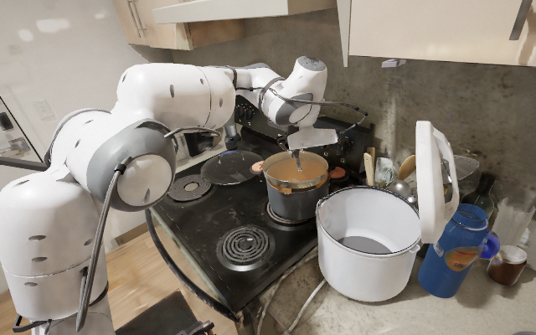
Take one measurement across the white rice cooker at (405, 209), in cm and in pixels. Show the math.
Actual span: about 42.3 cm
Opposite edges: (323, 275), (455, 169)
Span in pixels = sqrt((455 - 323)^2 + (275 - 169)^2) = 169 px
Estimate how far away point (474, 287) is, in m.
0.72
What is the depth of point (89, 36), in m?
1.65
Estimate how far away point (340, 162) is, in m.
0.95
